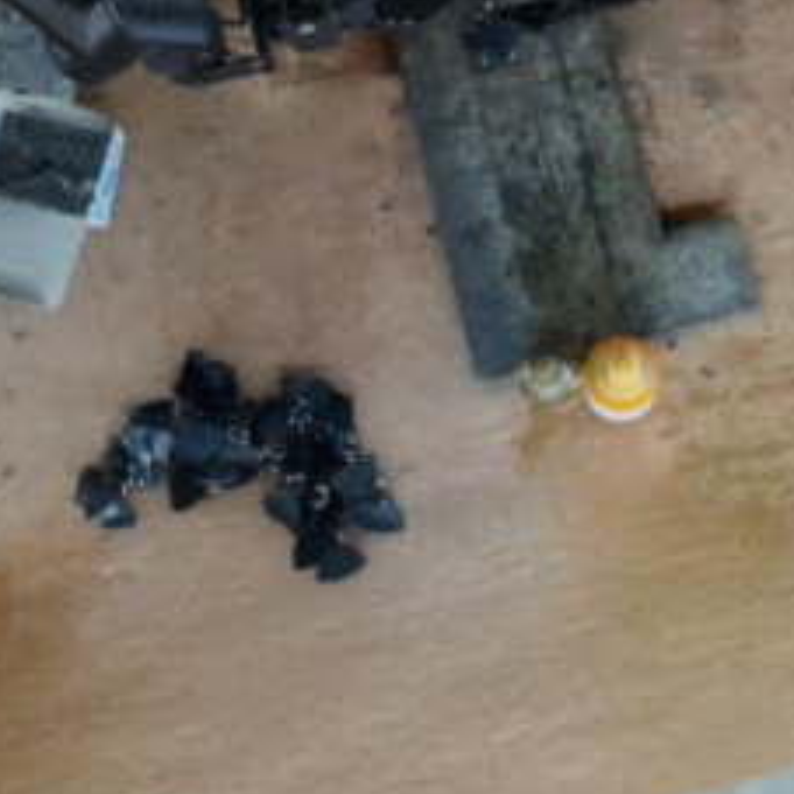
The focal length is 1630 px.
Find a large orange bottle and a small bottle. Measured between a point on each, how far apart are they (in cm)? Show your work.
Large orange bottle: at (631, 365), depth: about 147.8 cm
Small bottle: at (554, 397), depth: about 153.5 cm
Gap across the image: about 7.7 cm
Depth gap = 153.5 - 147.8 = 5.7 cm
Straight-line distance = sqrt(gap across the image^2 + depth gap^2) = sqrt(7.7^2 + 5.7^2) = 9.6 cm
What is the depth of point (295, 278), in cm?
168.8
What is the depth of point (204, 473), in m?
1.64
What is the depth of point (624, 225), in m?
1.68
